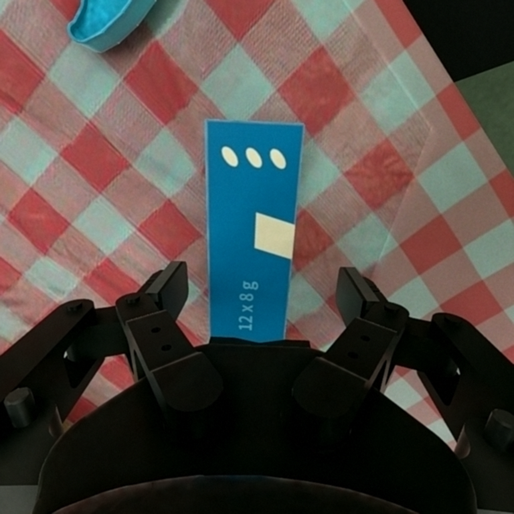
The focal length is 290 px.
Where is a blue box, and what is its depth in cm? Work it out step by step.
Pixel: (247, 156)
Opposite edges: (206, 229), (295, 233)
Span in the image = sqrt((295 - 206)**2 + (233 - 229)**2) = 89 px
Physical span ~ 4.0 cm
Distance = focal length * physical span / span in the image = 290 * 4.0 / 89 = 13.0 cm
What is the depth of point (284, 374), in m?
0.07
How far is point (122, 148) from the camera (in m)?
0.18
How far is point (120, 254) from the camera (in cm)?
20.0
